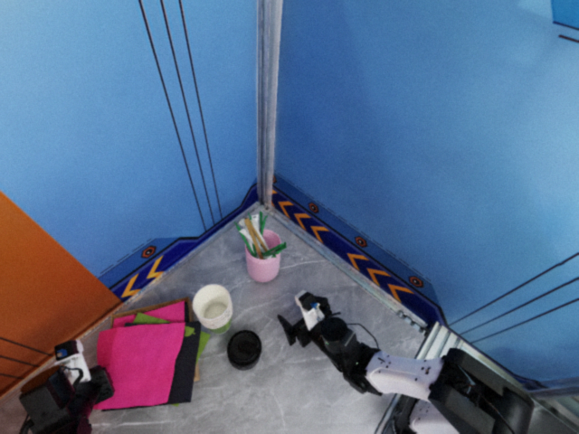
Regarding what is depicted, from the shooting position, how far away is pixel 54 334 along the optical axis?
73.1cm

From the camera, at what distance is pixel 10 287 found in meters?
0.567

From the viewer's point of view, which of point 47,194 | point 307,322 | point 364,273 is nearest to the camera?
point 47,194

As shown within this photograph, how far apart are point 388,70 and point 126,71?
48.0 centimetres

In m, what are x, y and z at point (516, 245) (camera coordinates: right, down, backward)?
(0.459, 0.058, -0.575)

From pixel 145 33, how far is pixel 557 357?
1.101 meters

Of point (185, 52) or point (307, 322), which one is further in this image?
point (307, 322)

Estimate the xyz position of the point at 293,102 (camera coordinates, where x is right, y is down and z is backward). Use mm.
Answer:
(11, -305, -755)

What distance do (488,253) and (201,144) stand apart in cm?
73.1

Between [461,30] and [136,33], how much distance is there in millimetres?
526

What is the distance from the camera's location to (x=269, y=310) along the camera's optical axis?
0.860m

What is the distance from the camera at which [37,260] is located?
57.9cm

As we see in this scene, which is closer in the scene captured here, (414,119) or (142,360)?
(414,119)

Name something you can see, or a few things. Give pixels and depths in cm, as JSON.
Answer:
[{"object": "black rectangular sheet", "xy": [189, 348], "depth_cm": 72.1}, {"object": "pink straw holder cup", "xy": [261, 269], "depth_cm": 83.8}, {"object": "pink rectangular sheet", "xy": [148, 363], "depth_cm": 68.8}, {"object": "pink napkin", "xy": [176, 309], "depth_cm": 78.9}]

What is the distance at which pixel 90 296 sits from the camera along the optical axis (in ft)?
2.460

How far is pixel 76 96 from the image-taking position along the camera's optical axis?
46.7 centimetres

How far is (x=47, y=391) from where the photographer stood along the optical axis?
0.468 metres

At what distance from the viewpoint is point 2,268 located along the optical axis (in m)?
0.535
